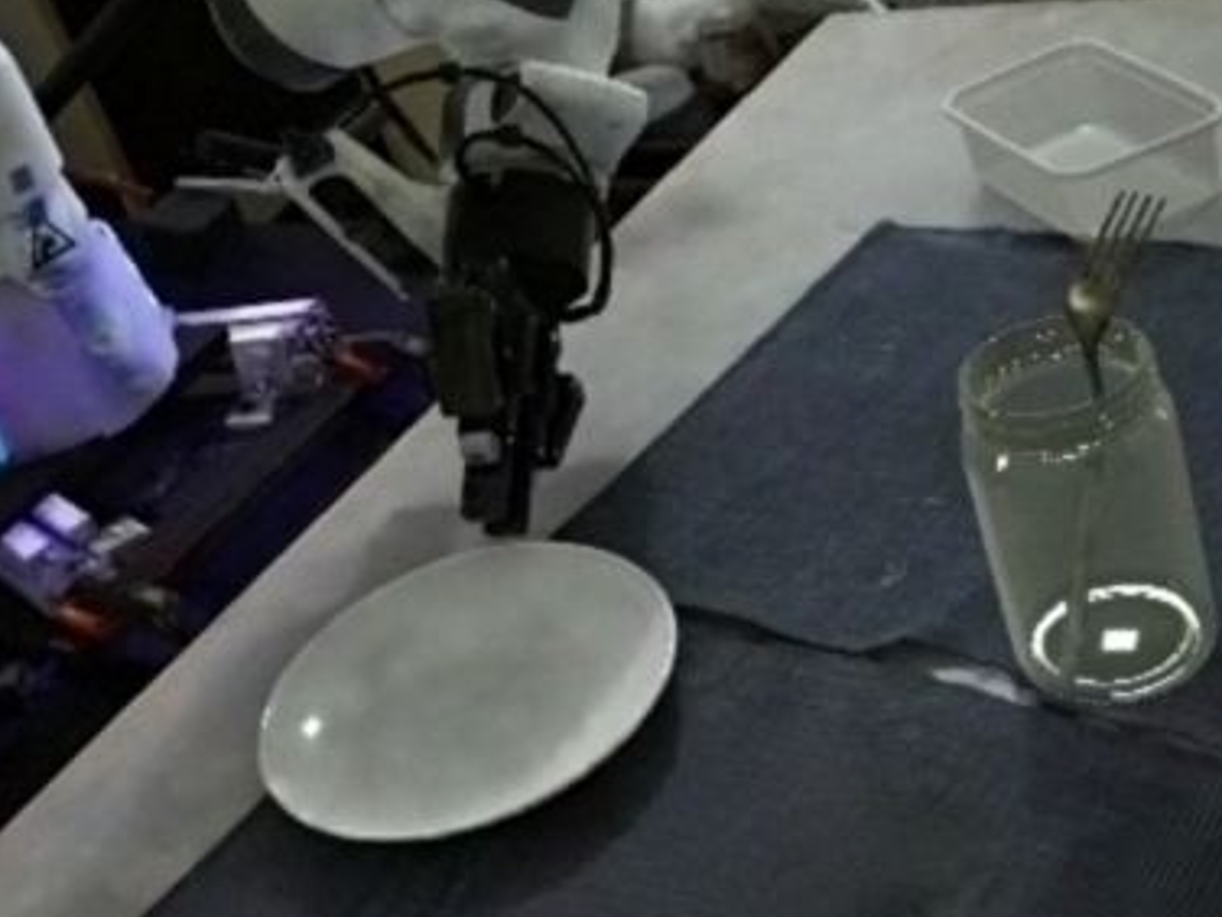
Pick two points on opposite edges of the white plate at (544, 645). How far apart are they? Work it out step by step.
Physical size ~ 19.6 cm
Edge pixels: (269, 790), (665, 592)
Size in pixels = sqrt((665 - 269)**2 + (790 - 592)**2) = 443 px
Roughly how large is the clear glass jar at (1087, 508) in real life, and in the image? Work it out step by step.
Physical size ~ 15.0 cm
Edge pixels: (1040, 318), (1135, 699)
Size in pixels = sqrt((1135 - 1040)**2 + (699 - 318)**2) = 393 px
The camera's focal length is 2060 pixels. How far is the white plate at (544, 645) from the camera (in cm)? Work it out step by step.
Depth = focal length * physical size / size in pixels = 2060 * 19.6 / 443 = 91.1 cm
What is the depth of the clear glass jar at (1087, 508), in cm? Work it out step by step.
Depth = focal length * physical size / size in pixels = 2060 * 15.0 / 393 = 78.6 cm
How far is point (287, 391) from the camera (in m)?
1.282
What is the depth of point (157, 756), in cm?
99.6
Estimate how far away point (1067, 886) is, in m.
0.731
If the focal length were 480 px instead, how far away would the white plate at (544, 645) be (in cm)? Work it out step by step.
Depth = focal length * physical size / size in pixels = 480 * 19.6 / 443 = 21.2 cm
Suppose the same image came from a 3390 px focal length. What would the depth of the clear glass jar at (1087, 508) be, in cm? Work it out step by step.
Depth = focal length * physical size / size in pixels = 3390 * 15.0 / 393 = 129.4 cm
